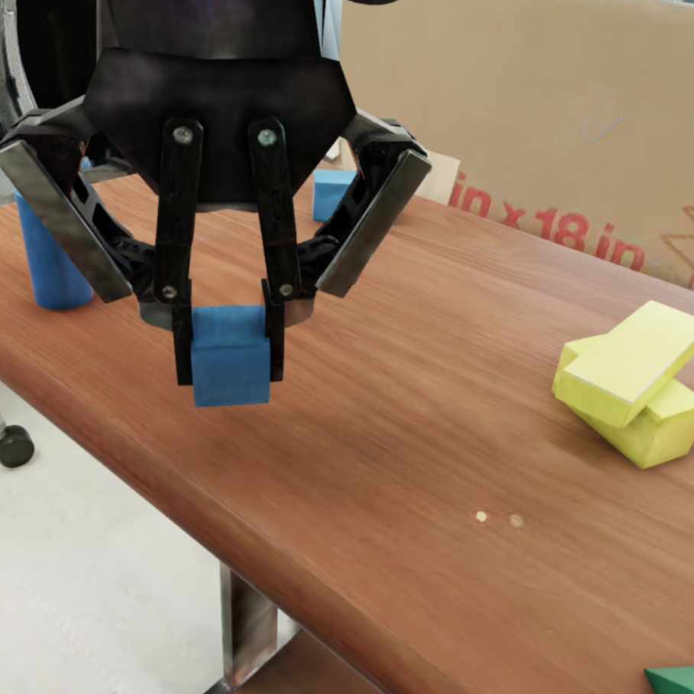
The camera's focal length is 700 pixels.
- the spot at column 554, row 49 depth from viewpoint: 19.7 inches
- lens-to-long yellow block at pixel column 638, row 342 distance: 11.8 inches
- the blue cube at pixel column 244, row 347 → the long yellow block at pixel column 638, row 342 length: 6.6 inches
